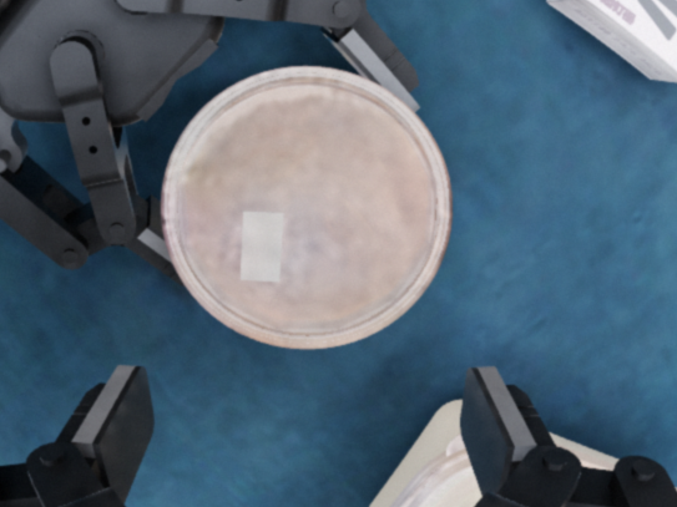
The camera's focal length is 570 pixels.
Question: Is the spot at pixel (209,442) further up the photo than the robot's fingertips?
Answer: no

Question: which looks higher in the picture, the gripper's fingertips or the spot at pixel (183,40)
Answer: the spot at pixel (183,40)

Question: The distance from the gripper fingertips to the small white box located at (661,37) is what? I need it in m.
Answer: approximately 0.176 metres

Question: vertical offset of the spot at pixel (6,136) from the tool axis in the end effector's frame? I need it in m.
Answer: up: 0.069 metres

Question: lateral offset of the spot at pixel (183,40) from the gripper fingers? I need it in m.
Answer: left: 0.034 metres

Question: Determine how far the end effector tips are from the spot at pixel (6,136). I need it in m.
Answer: approximately 0.119 metres

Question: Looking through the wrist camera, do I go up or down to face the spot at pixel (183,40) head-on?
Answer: up

